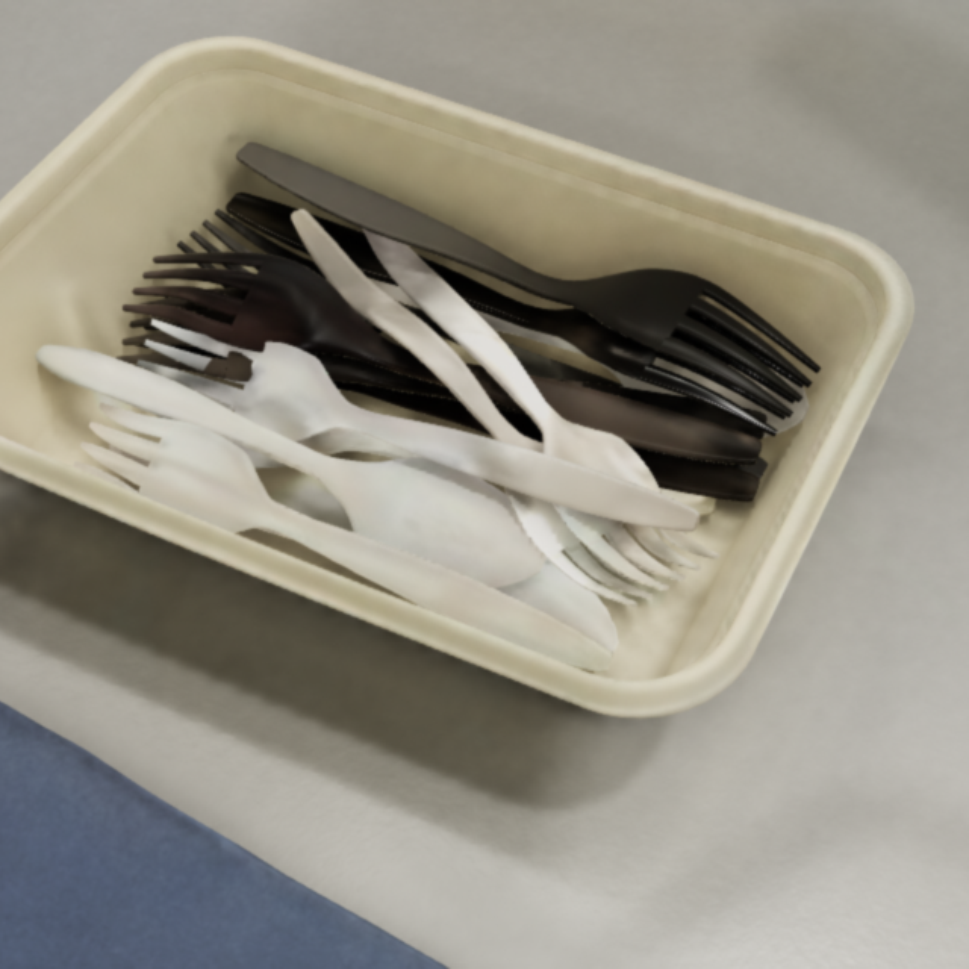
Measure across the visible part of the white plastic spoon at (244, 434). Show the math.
Real size ≈ 14.1 cm
Endpoints: (38, 351), (546, 557)
Size in the image = √((546 - 38)² + (557 - 351)²) = 548 px
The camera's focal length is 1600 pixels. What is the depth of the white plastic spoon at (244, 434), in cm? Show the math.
Depth = focal length × real size / size in the image = 1600 × 14.1 / 548 = 41.2 cm
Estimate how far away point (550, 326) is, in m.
0.43
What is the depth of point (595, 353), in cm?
41.0
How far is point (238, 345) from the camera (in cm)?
41.2
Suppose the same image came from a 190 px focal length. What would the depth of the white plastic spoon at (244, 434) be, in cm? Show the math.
Depth = focal length × real size / size in the image = 190 × 14.1 / 548 = 4.9 cm
